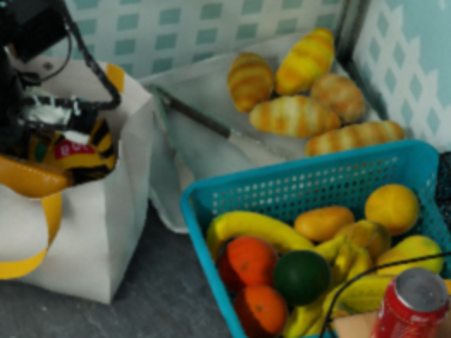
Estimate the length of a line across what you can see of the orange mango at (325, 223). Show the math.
True span ≈ 7.8 cm
Edge pixels: (296, 230), (354, 218)
Span in pixels = √((354 - 296)² + (230 - 218)²) = 59 px
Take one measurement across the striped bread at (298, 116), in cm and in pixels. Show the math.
True span ≈ 11.8 cm
Edge pixels: (249, 116), (337, 116)
Span in pixels = 337 - 249 = 88 px
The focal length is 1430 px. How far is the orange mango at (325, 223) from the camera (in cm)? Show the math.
Depth = focal length · true span / span in pixels = 1430 · 7.8 / 59 = 189.1 cm
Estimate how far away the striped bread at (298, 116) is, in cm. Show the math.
Depth = focal length · true span / span in pixels = 1430 · 11.8 / 88 = 191.8 cm
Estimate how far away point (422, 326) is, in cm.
146.5
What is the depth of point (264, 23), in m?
2.042
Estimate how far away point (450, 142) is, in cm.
184.1
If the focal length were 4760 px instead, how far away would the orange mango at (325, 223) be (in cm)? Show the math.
Depth = focal length · true span / span in pixels = 4760 · 7.8 / 59 = 629.3 cm
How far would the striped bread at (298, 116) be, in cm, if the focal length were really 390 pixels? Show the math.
Depth = focal length · true span / span in pixels = 390 · 11.8 / 88 = 52.3 cm
